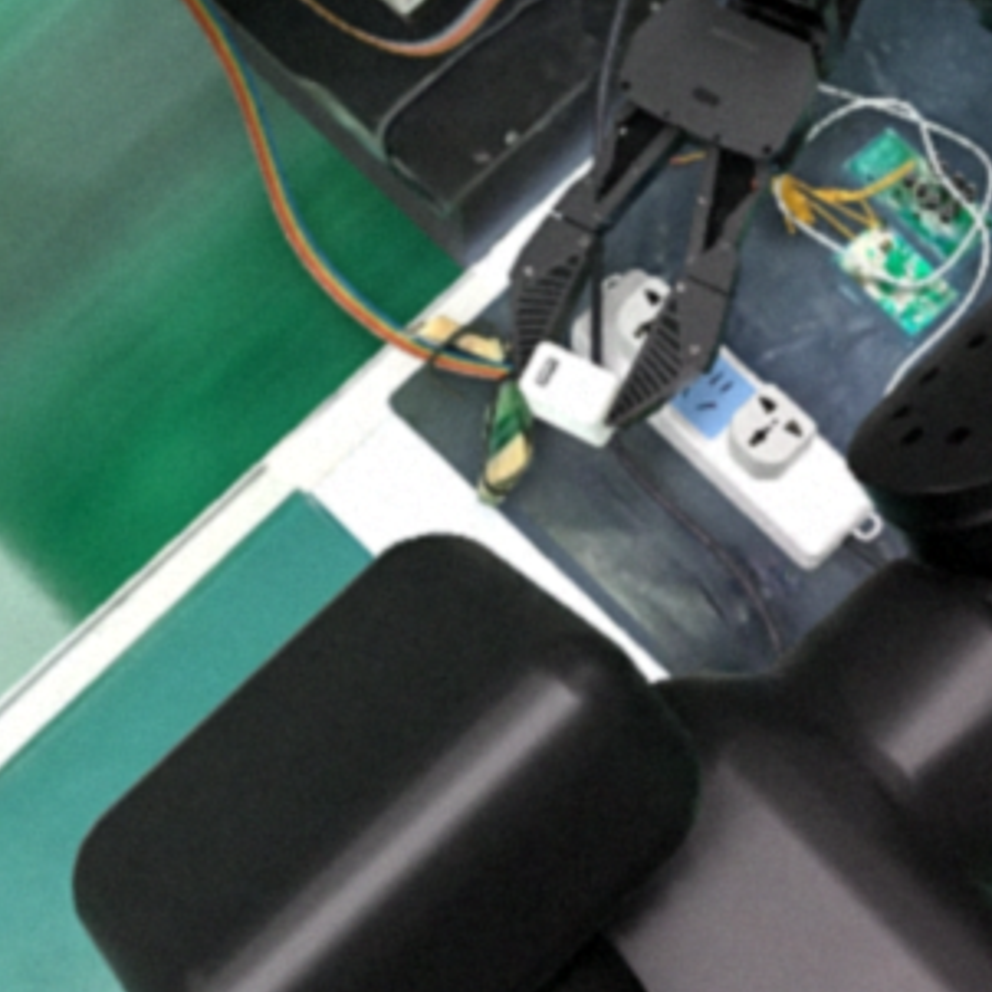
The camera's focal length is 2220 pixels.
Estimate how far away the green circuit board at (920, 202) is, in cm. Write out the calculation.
Real size ≈ 7.6 cm
Opposite edges: (864, 146), (961, 244)
Size in the image = √((961 - 864)² + (244 - 146)²) = 138 px
Distance = focal length · real size / size in the image = 2220 · 7.6 / 138 = 122.3 cm
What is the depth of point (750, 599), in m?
1.128
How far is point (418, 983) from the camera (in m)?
0.526
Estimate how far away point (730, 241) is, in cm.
97.0
